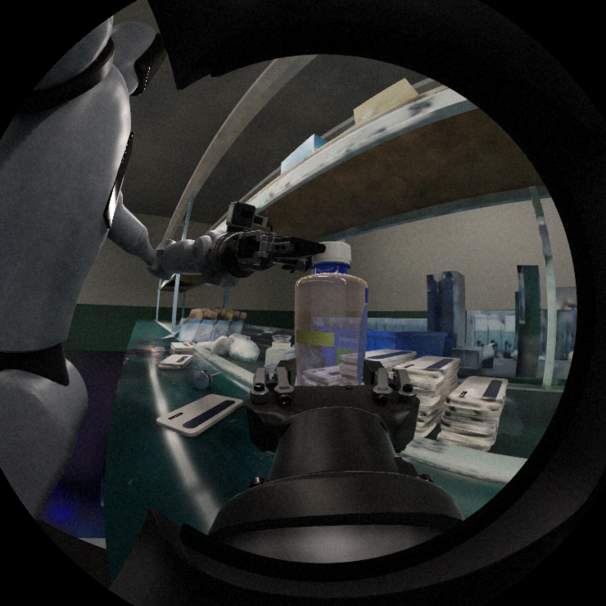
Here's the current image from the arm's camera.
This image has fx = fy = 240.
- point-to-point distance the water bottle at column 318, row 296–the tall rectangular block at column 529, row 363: 75 centimetres
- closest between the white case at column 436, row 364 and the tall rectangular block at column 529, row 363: the white case
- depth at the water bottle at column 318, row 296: 19 centimetres
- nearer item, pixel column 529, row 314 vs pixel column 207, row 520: pixel column 207, row 520
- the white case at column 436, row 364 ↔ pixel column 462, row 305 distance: 70 centimetres
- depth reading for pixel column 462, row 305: 87 centimetres
